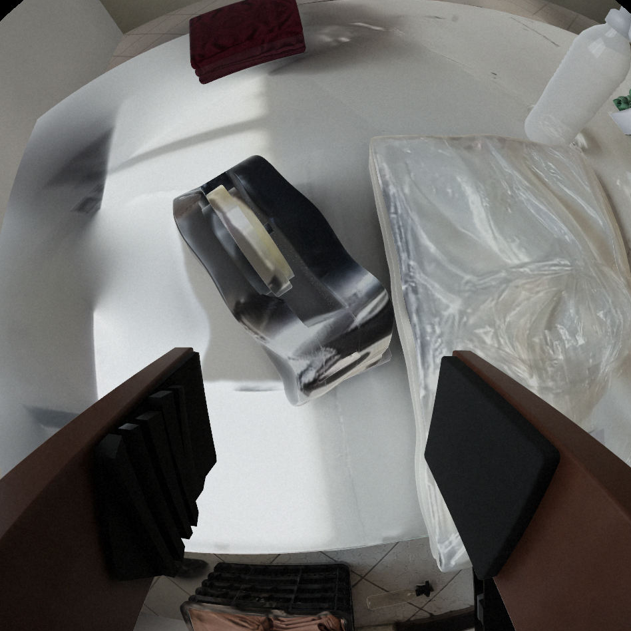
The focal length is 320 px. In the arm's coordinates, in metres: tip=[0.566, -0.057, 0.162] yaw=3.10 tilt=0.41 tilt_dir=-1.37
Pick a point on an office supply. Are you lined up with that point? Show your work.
Office supply: at (233, 231)
Spot straight below the gripper: (341, 385)
Gap right in the image ≈ -0.056 m
Gap up in the image ≈ 0.085 m
Image right, in the arm's axes = (cos(yaw), sin(yaw)) = (cos(3.10), sin(3.10)) = (-0.999, 0.042)
Image up, in the arm's axes = (-sin(yaw), cos(yaw)) = (-0.042, -0.999)
Move = gap right × image right + gap up × image up = -0.056 × (-0.999, 0.042) + 0.085 × (-0.042, -0.999) = (0.052, -0.087) m
Target = tip + move = (0.566, -0.057) + (0.052, -0.087) = (0.618, -0.144) m
Length of the move = √(0.052² + (-0.087)²) = 0.101 m
Lined up (within 0.02 m)? 0.101 ≥ 0.02, so no
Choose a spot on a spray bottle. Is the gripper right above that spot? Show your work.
Spray bottle: at (554, 112)
Spot straight below the gripper: (341, 385)
Gap right in the image ≈ 0.224 m
Gap up in the image ≈ 0.270 m
Image right, in the arm's axes = (cos(yaw), sin(yaw)) = (cos(3.10), sin(3.10)) = (-0.999, 0.042)
Image up, in the arm's axes = (-sin(yaw), cos(yaw)) = (-0.042, -0.999)
Move = gap right × image right + gap up × image up = 0.224 × (-0.999, 0.042) + 0.270 × (-0.042, -0.999) = (-0.235, -0.260) m
Target = tip + move = (0.566, -0.057) + (-0.235, -0.260) = (0.331, -0.317) m
Length of the move = √((-0.235)² + (-0.260)²) = 0.350 m
Lined up (within 0.02 m)? 0.350 ≥ 0.02, so no
